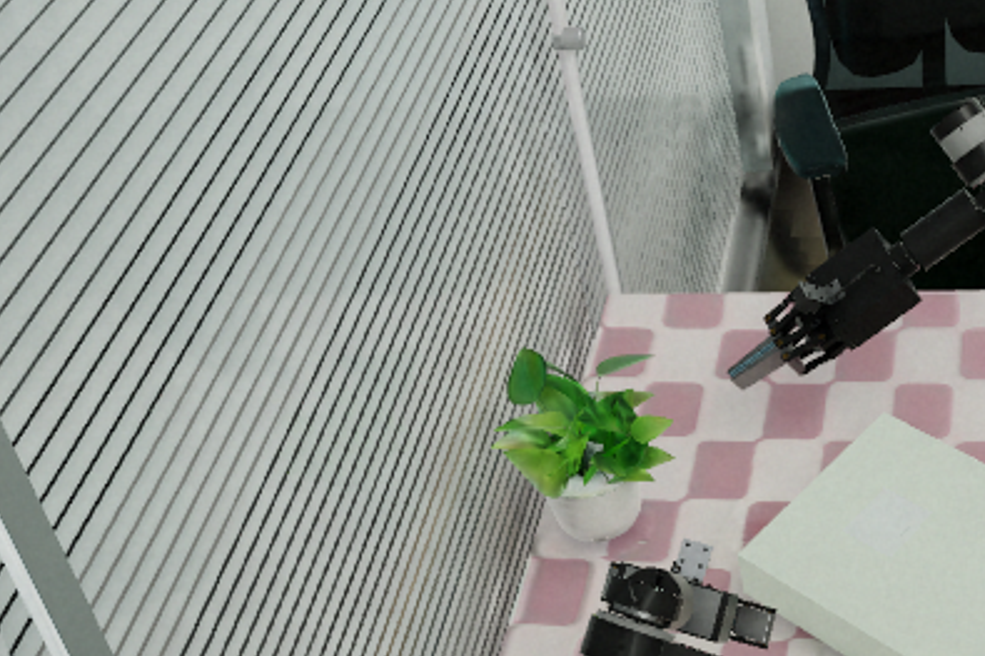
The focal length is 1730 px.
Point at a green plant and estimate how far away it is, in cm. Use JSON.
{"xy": [589, 497], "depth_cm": 175.5}
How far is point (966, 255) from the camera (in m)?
2.585
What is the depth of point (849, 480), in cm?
176.1
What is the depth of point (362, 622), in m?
1.512
